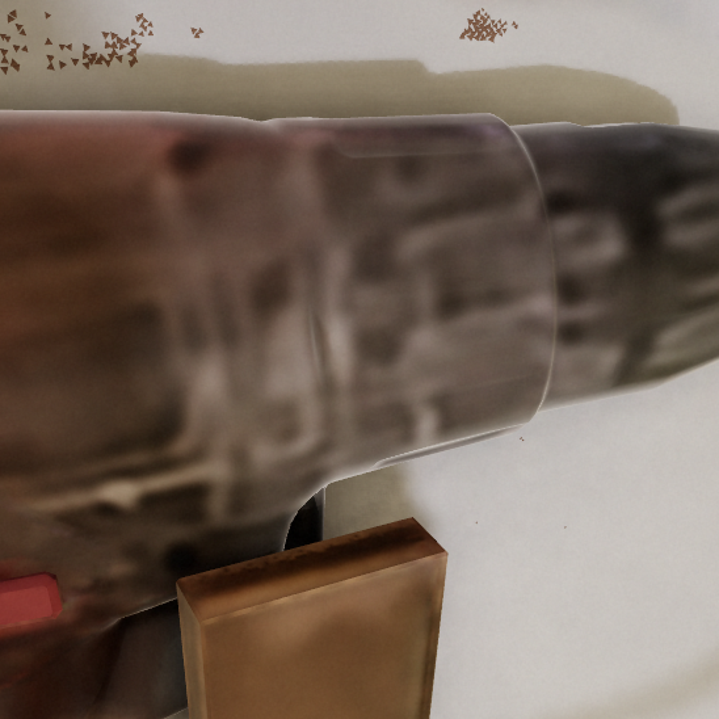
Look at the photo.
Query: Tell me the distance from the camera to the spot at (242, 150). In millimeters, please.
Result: About 107 millimetres
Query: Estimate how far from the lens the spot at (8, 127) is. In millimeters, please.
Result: About 103 millimetres
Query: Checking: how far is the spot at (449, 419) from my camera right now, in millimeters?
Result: About 117 millimetres
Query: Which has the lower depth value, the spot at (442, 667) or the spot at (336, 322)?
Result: The spot at (336, 322)
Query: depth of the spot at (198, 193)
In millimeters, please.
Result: About 102 millimetres
